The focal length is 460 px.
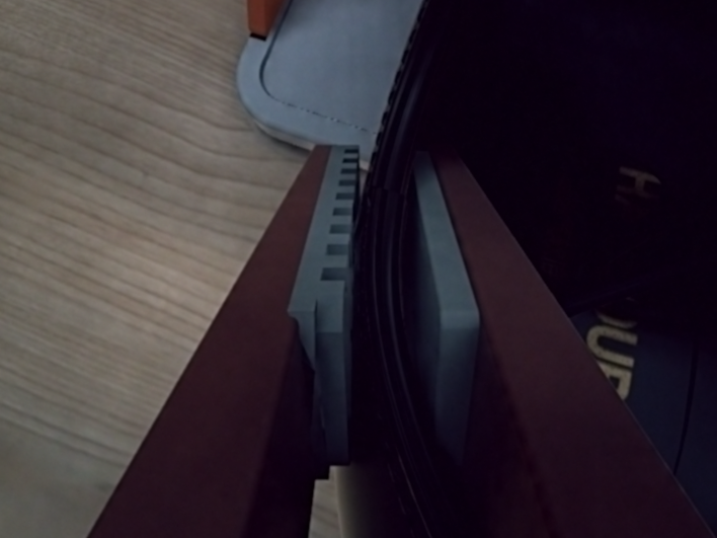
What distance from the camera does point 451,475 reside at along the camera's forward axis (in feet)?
0.281

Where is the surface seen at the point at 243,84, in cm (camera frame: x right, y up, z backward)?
(-3.9, 6.4, -15.6)

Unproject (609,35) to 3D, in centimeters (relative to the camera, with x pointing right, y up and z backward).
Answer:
(6.0, 5.6, -10.2)

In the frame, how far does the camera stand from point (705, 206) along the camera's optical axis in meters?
0.057

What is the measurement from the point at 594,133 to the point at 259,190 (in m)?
0.109

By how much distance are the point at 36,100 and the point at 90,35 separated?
0.032m

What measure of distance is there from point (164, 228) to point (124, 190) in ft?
0.071

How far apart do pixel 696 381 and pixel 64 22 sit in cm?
23.5

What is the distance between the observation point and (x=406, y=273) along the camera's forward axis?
92mm

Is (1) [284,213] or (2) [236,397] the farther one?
(1) [284,213]

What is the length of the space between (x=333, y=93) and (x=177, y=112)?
0.061 m

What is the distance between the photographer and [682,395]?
8.4 cm

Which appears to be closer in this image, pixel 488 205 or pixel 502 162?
pixel 488 205

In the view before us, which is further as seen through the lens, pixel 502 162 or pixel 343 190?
pixel 502 162

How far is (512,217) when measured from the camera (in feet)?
0.311

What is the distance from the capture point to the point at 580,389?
0.092ft

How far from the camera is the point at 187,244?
16.4cm

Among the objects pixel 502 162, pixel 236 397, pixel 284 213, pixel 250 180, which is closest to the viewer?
pixel 236 397

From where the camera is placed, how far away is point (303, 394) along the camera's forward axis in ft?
0.122

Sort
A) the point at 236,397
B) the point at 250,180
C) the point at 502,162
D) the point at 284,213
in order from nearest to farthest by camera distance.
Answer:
the point at 236,397 < the point at 284,213 < the point at 502,162 < the point at 250,180

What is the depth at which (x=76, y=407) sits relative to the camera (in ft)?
0.534

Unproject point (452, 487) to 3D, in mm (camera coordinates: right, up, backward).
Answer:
(8, -18, -39)
